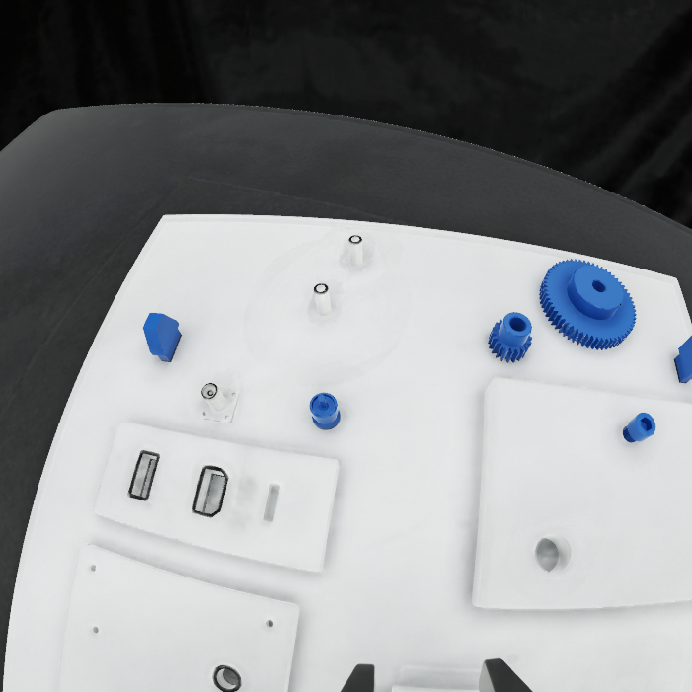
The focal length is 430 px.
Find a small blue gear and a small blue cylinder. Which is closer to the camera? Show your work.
Small blue gear: pixel (509, 340), depth ≈ 20.6 cm
Small blue cylinder: pixel (328, 417), depth ≈ 18.6 cm
Depths: 18.6 < 20.6
Answer: small blue cylinder
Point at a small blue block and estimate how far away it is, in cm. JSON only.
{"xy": [157, 332], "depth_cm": 19.3}
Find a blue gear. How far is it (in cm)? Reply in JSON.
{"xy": [590, 300], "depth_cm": 21.5}
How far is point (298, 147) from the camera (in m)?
0.320
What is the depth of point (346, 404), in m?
0.205
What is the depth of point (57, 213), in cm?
29.0
